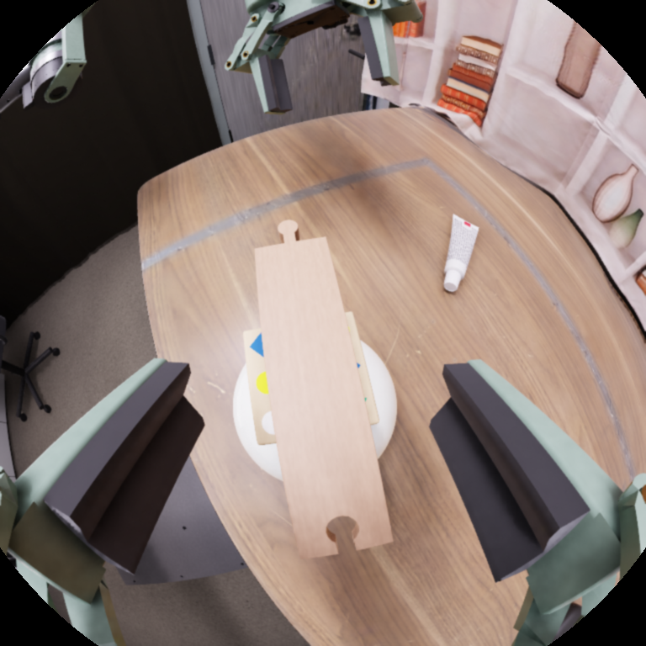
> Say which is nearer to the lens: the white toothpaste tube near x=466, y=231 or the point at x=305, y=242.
The point at x=305, y=242
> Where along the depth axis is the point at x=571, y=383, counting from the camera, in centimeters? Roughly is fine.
23 centimeters
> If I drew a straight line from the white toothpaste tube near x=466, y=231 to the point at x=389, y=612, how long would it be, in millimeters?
433 millimeters
